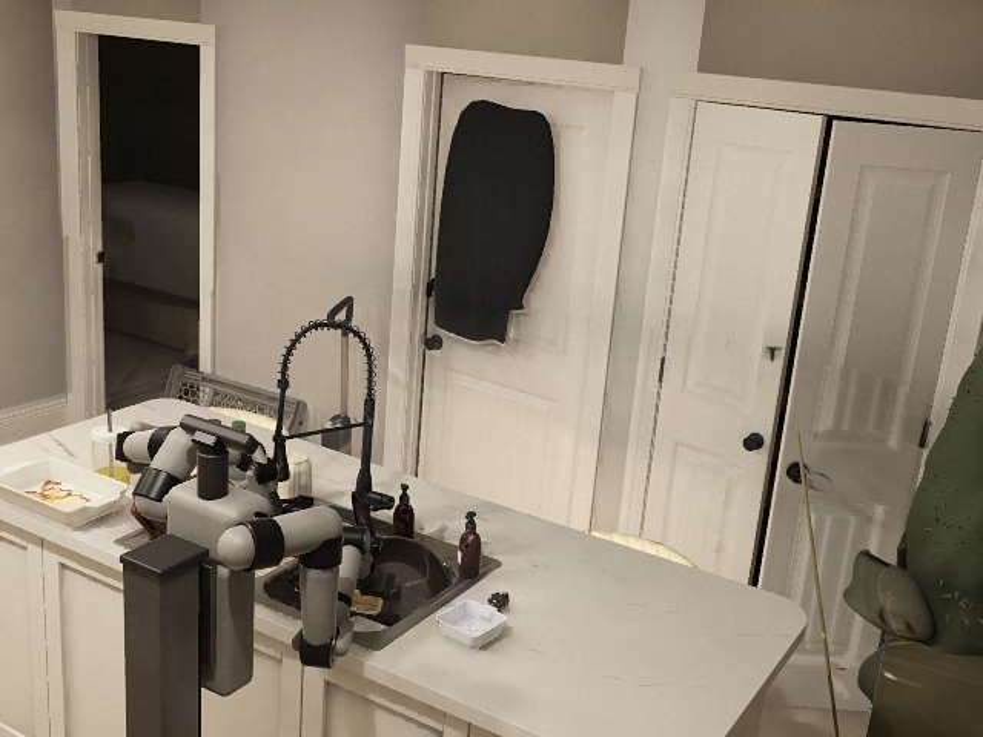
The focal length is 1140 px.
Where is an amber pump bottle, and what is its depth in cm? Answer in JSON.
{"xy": [466, 570], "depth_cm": 281.3}
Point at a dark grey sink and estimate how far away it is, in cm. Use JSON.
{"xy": [449, 559], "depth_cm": 292.1}
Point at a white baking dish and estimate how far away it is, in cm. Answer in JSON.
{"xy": [65, 493], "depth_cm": 309.3}
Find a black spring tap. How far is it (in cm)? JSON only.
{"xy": [386, 530], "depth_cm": 302.8}
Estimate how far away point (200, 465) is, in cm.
218.4
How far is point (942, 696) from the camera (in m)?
3.229
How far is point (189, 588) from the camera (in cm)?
215.3
